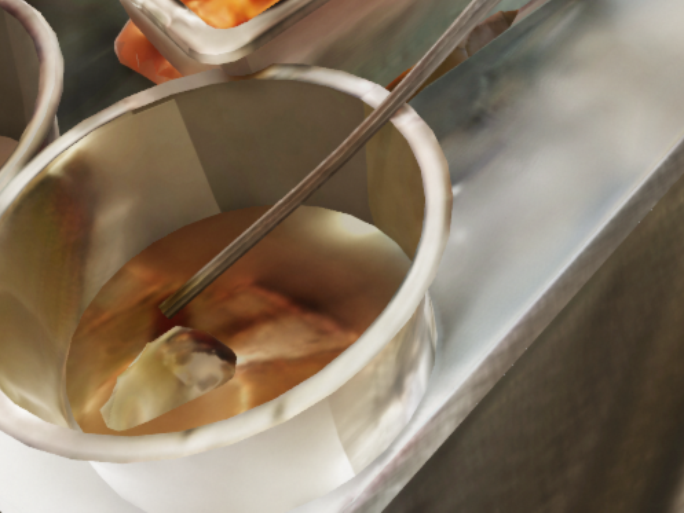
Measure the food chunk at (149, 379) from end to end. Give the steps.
Physical size: about 6.9 cm
Edge pixels: (108, 400), (222, 343)
Apparent size = sqrt((222 - 108)^2 + (400 - 343)^2) = 127 px
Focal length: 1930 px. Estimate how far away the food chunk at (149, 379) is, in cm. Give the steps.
Depth = focal length * physical size / apparent size = 1930 * 6.9 / 127 = 104.9 cm
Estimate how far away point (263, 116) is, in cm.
114.8
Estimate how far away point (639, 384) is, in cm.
127.1
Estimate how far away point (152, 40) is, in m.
1.300
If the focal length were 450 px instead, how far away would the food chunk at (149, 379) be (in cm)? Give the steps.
Depth = focal length * physical size / apparent size = 450 * 6.9 / 127 = 24.4 cm
